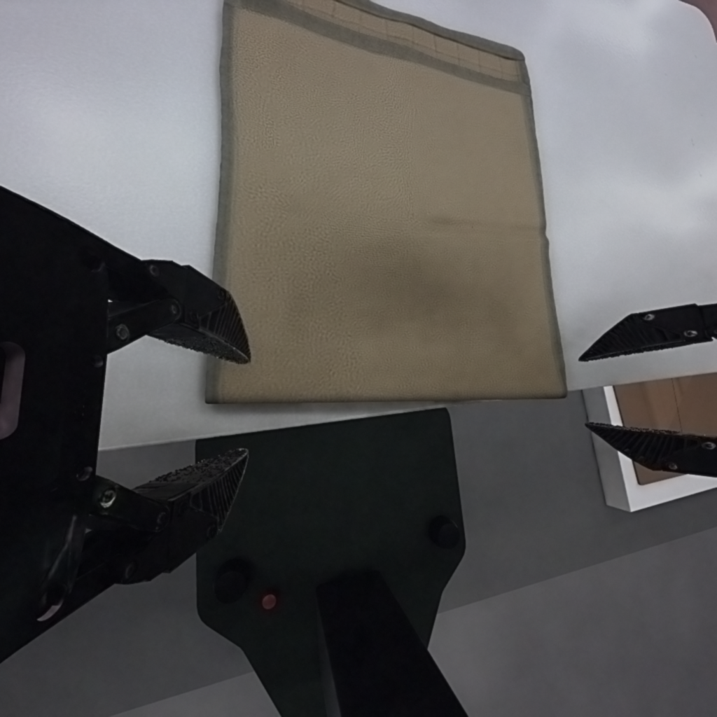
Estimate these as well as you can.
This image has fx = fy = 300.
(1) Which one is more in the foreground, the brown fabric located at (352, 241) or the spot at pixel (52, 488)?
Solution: the spot at pixel (52, 488)
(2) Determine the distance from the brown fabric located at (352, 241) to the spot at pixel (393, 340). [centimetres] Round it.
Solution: 10 centimetres
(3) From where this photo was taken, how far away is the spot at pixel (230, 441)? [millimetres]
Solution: 641 millimetres
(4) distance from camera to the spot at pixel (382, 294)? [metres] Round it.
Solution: 0.27 metres
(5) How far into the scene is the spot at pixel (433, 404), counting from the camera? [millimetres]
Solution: 275 millimetres
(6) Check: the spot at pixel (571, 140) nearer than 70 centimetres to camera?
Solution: yes
